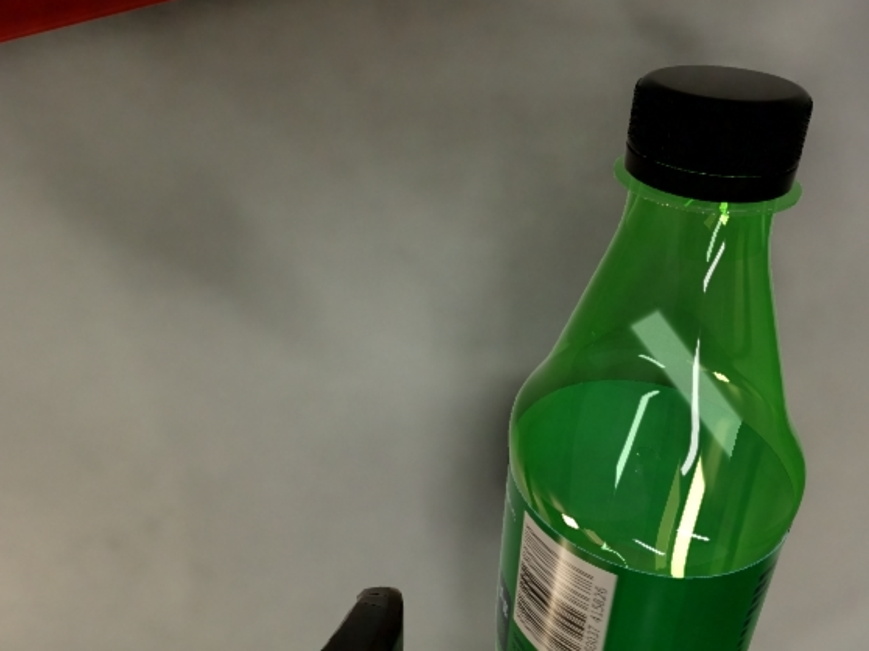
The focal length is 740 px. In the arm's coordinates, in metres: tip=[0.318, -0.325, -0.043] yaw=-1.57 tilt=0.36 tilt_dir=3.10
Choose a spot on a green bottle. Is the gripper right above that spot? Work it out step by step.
Green bottle: at (606, 433)
Spot straight below the gripper: (689, 522)
Offset right in the picture ≈ -0.014 m
Offset up in the picture ≈ 0.011 m
Picture right, in the arm's axes = (cos(yaw), sin(yaw)) = (cos(-1.57), sin(-1.57)) = (0.001, -1.000)
Picture up, in the arm's axes = (-sin(yaw), cos(yaw)) = (1.000, 0.001)
Move = offset right * picture right + offset up * picture up = -0.014 * (0.001, -1.000) + 0.011 * (1.000, 0.001) = (0.011, 0.014) m
New position = tip + move = (0.318, -0.325) + (0.011, 0.014) = (0.329, -0.311) m
Length of the move = sqrt(0.011^2 + 0.014^2) = 0.018 m
Lined up (within 0.02 m)? 0.018 < 0.02, so yes
